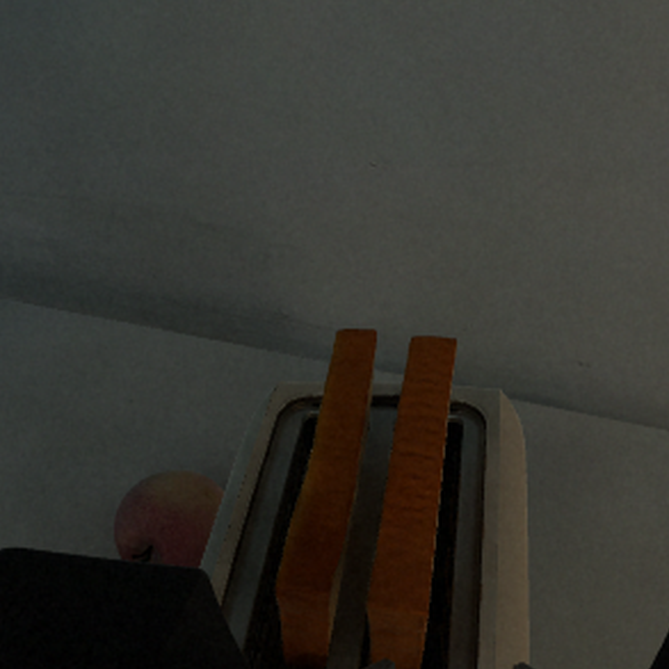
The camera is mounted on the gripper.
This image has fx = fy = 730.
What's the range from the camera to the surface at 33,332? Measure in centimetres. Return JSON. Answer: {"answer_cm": 70.6}
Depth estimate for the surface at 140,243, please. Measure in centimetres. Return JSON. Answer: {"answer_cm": 64.3}
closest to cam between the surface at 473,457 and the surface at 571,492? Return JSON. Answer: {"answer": "surface at 473,457"}
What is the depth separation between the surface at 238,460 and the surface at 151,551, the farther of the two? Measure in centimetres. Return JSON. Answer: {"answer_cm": 11.2}
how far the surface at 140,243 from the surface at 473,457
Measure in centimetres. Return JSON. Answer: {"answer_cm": 43.7}
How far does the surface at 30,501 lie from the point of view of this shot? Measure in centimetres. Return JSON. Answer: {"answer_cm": 52.4}
